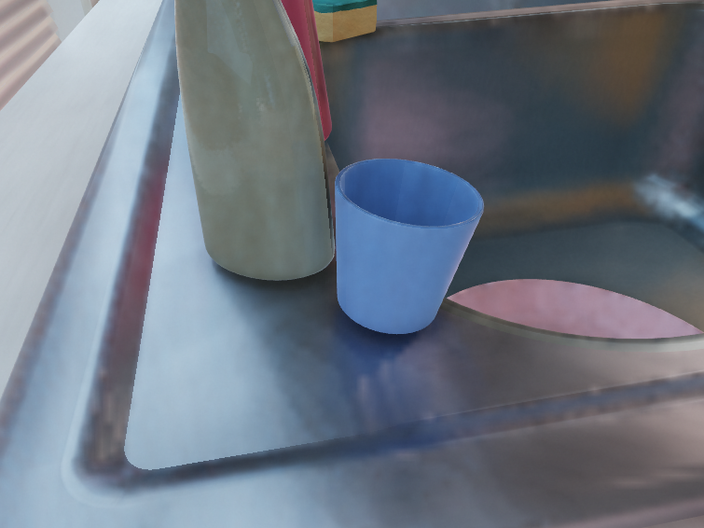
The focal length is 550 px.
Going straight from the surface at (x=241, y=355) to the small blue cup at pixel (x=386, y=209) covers 6 centimeters.
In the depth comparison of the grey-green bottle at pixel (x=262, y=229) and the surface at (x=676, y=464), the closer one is the surface at (x=676, y=464).
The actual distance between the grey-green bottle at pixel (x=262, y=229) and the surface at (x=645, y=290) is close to 42 centimeters.
